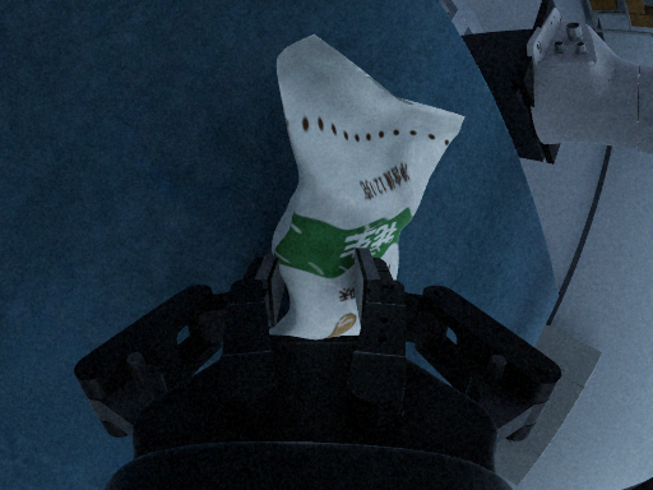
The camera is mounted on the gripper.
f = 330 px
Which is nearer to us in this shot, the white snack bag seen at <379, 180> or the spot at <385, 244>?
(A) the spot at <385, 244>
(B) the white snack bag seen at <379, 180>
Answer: B
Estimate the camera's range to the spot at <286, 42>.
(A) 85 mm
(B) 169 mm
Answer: B
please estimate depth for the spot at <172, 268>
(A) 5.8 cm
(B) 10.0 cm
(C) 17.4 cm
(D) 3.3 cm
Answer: C
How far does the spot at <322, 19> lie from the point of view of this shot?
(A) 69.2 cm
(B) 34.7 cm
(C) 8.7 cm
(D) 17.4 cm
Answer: D
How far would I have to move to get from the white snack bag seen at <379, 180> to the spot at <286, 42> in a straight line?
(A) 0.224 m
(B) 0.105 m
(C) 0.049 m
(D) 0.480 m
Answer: B
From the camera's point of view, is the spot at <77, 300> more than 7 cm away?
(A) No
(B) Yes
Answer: B
